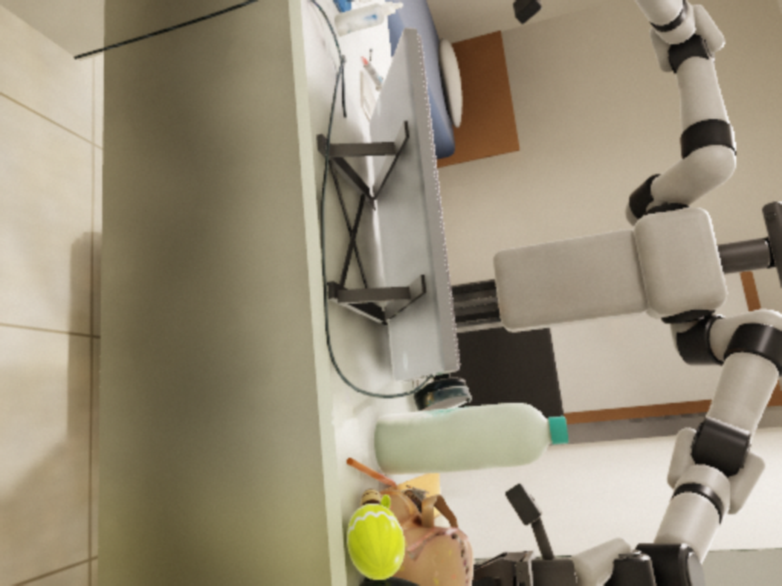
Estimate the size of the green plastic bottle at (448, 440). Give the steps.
Actual size ≈ 19.3 cm
Edges: (374, 447), (549, 431)
Apparent size = √((549 - 374)² + (447 - 431)²) = 176 px
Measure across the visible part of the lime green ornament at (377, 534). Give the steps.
Actual size ≈ 5.0 cm
Edges: (347, 534), (402, 534)
Apparent size = 402 - 347 = 55 px
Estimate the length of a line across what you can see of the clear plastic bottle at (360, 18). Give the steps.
Actual size ≈ 6.5 cm
Edges: (336, 26), (383, 12)
Apparent size = √((383 - 336)² + (26 - 12)²) = 49 px
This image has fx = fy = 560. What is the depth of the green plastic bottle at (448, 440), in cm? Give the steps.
Depth = focal length × actual size / apparent size = 560 × 19.3 / 176 = 61.4 cm
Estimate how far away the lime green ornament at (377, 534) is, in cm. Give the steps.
Depth = focal length × actual size / apparent size = 560 × 5.0 / 55 = 50.9 cm
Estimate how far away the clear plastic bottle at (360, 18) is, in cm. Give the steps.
Depth = focal length × actual size / apparent size = 560 × 6.5 / 49 = 74.3 cm
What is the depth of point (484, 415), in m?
0.611
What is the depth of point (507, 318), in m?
1.131
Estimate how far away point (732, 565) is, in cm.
98.8
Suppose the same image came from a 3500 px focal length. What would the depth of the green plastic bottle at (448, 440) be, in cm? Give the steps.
Depth = focal length × actual size / apparent size = 3500 × 19.3 / 176 = 383.8 cm
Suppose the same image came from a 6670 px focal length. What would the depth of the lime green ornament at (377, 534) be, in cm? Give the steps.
Depth = focal length × actual size / apparent size = 6670 × 5.0 / 55 = 606.4 cm
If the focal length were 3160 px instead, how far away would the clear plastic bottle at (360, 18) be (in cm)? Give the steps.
Depth = focal length × actual size / apparent size = 3160 × 6.5 / 49 = 419.2 cm
